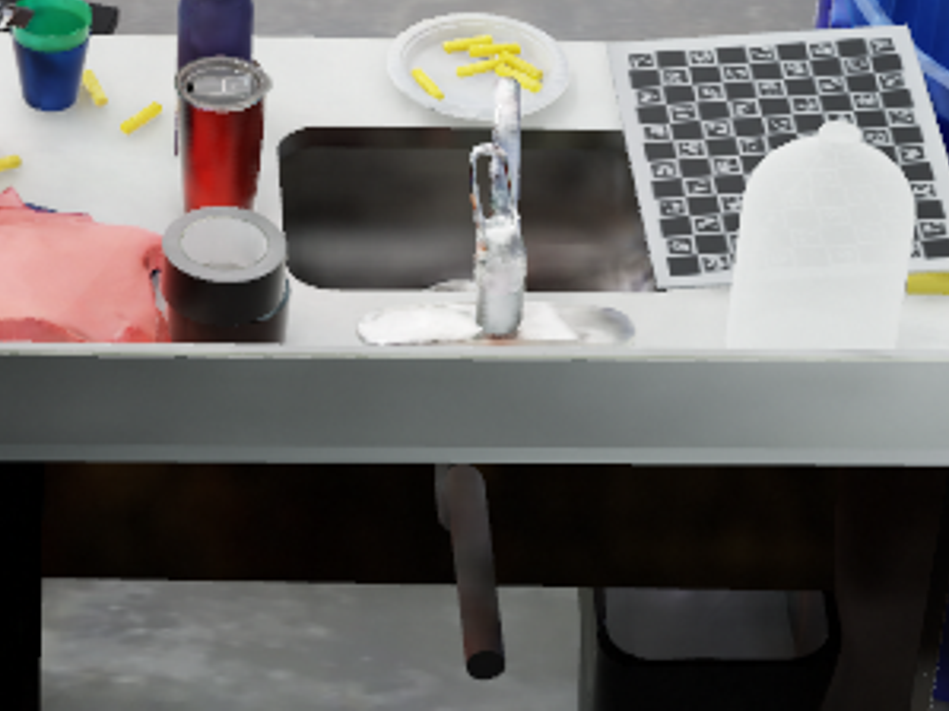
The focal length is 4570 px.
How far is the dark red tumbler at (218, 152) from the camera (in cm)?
429.1
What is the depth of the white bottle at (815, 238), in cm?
411.6
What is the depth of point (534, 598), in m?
5.26
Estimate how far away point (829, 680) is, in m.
4.67
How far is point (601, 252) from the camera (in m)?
4.58
